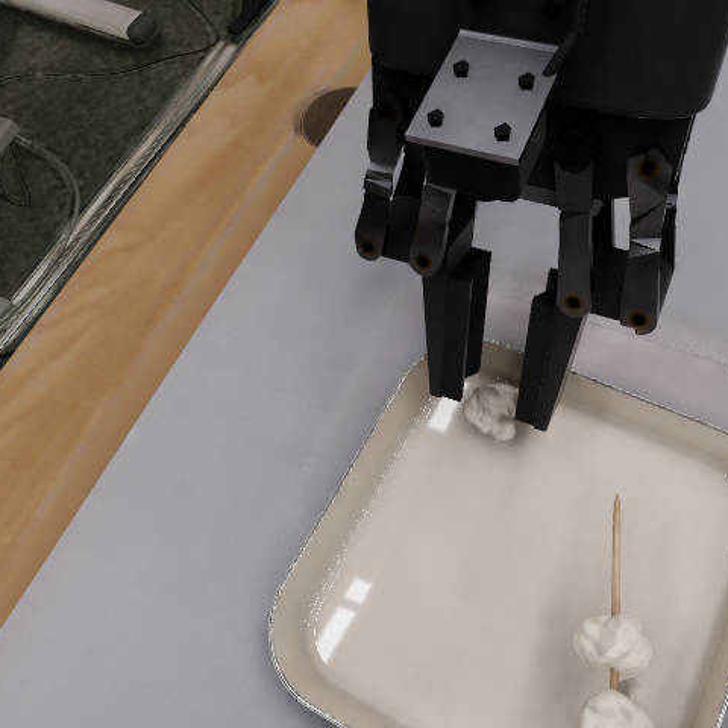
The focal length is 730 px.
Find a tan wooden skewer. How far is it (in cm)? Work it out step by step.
Location: (615, 543)
Opposite edges: (615, 499), (615, 615)
Apparent size = 615 − 499 = 116 px
Real size ≈ 3.6 cm
Distance = focal length × real size ÷ apparent size = 730 × 3.6 ÷ 116 = 22.7 cm
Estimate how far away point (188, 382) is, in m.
0.329
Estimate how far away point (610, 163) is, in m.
0.196
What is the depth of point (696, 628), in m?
0.257
